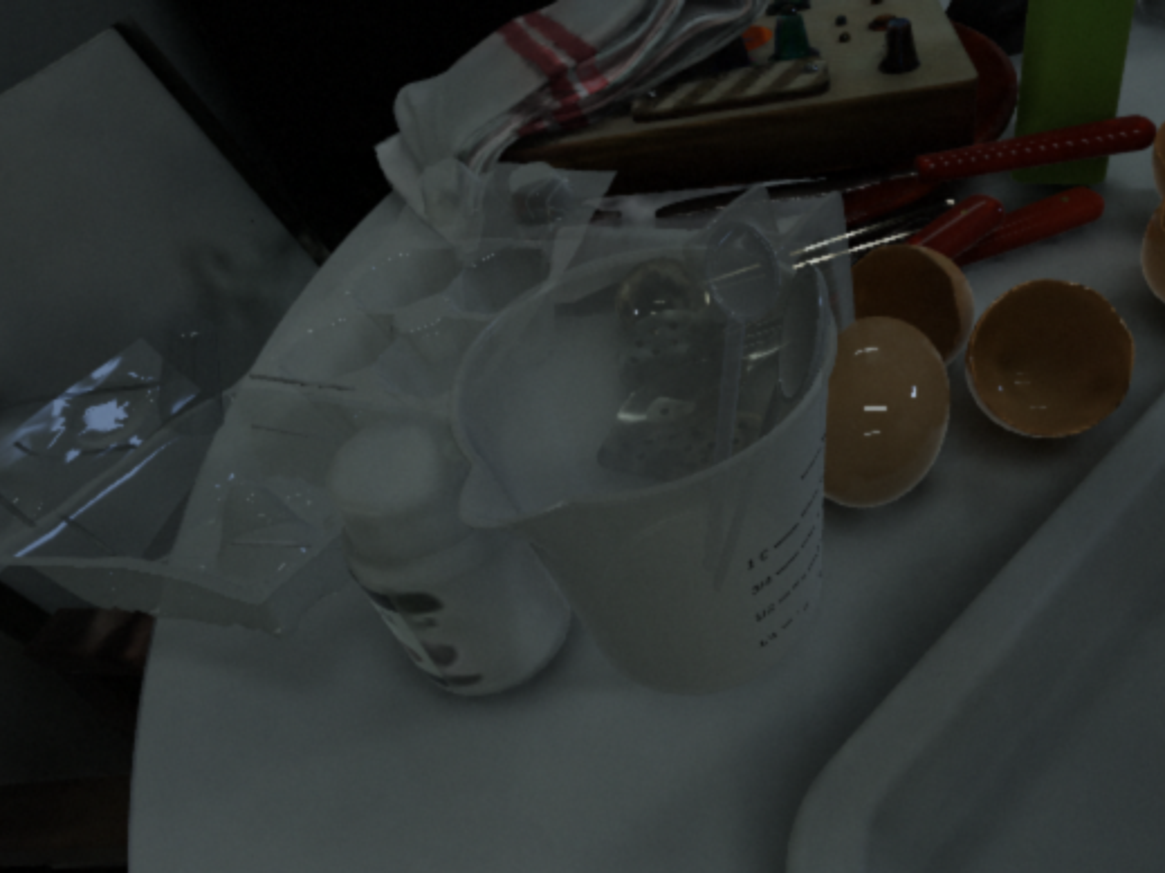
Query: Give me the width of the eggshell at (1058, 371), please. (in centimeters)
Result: Best guess: 4.7 cm.
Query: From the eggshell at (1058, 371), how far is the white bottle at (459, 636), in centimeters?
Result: Approximately 19.7 cm.
